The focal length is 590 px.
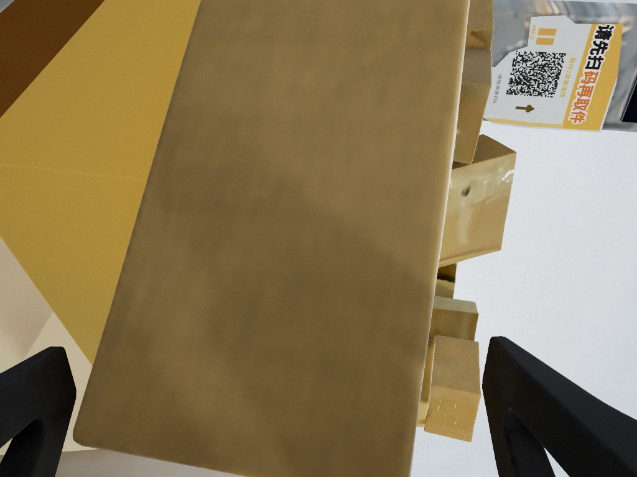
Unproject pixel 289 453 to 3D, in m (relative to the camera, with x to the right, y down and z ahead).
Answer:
(-0.005, 0.037, 0.102)

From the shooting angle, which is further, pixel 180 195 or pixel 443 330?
pixel 443 330

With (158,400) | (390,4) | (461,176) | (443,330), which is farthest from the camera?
(443,330)

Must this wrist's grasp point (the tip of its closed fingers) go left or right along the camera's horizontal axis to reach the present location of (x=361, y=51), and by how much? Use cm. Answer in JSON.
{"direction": "right", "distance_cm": 1.8}

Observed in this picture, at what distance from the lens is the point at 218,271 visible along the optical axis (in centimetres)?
11.5

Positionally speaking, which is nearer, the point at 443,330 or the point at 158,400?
the point at 158,400

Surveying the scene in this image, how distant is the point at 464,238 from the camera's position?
856 millimetres

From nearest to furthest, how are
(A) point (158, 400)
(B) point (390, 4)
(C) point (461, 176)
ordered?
(A) point (158, 400) → (B) point (390, 4) → (C) point (461, 176)

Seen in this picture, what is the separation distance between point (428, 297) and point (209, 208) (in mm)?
47

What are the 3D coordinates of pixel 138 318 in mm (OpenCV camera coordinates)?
(-35, 16, 114)

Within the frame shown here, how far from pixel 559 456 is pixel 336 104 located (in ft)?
0.26

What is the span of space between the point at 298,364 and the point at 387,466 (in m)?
0.02

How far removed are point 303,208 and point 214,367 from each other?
3.5 cm

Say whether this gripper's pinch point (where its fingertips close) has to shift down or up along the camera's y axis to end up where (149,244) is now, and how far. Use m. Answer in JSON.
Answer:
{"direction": "up", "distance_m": 0.026}

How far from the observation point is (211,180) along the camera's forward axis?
122 millimetres

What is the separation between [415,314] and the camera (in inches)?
4.23

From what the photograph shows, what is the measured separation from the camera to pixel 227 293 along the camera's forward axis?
113mm

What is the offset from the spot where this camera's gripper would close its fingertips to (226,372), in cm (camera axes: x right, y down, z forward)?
(-0.8, -0.2, -1.7)

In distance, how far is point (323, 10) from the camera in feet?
0.44

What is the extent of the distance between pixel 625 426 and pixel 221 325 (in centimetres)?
6.8

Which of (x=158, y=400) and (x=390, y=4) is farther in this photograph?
(x=390, y=4)

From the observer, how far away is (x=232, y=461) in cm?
10.3

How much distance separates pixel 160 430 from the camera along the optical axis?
10.6 centimetres

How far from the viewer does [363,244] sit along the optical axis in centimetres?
11.3

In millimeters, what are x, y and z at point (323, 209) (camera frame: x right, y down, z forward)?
(1, -6, 116)

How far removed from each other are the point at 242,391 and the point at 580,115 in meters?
1.01

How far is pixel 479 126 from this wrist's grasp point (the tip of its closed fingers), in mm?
644
